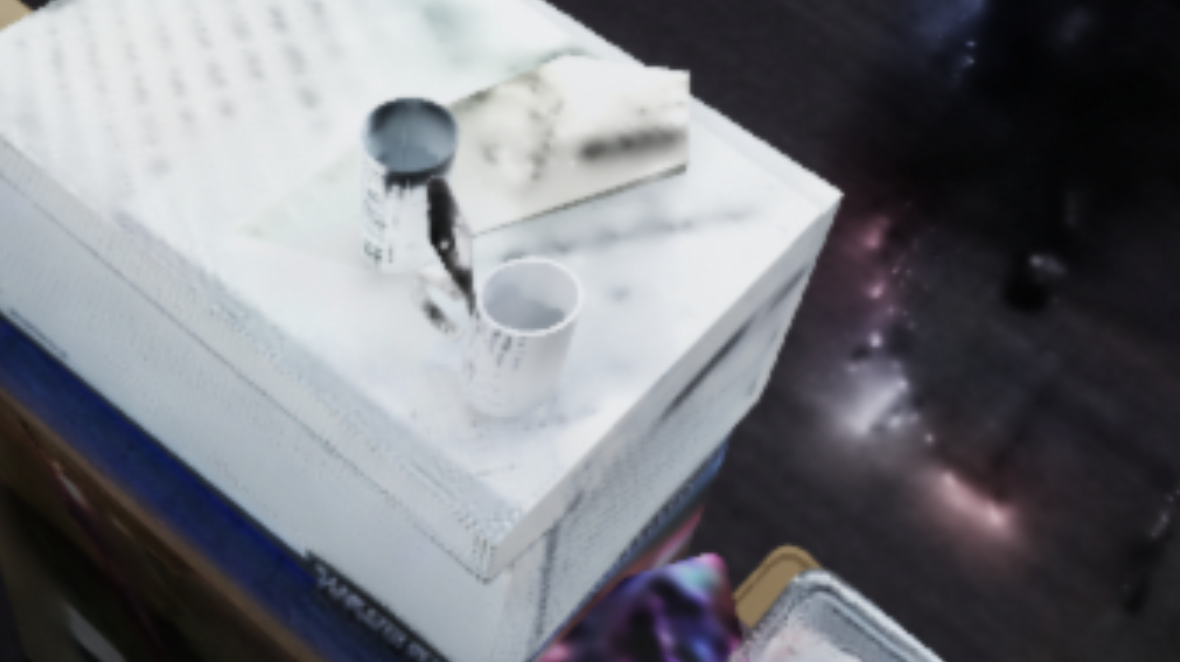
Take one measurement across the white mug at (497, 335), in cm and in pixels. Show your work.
True size: about 8.6 cm
Edge pixels: (497, 270), (497, 416)
Size in pixels = 416 - 270 = 146 px
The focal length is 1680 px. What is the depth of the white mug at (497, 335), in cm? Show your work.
Depth = focal length * true size / size in pixels = 1680 * 8.6 / 146 = 99.0 cm
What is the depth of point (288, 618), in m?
1.132
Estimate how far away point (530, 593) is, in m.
1.042
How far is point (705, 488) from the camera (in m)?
1.418
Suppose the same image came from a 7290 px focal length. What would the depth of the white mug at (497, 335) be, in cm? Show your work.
Depth = focal length * true size / size in pixels = 7290 * 8.6 / 146 = 429.4 cm
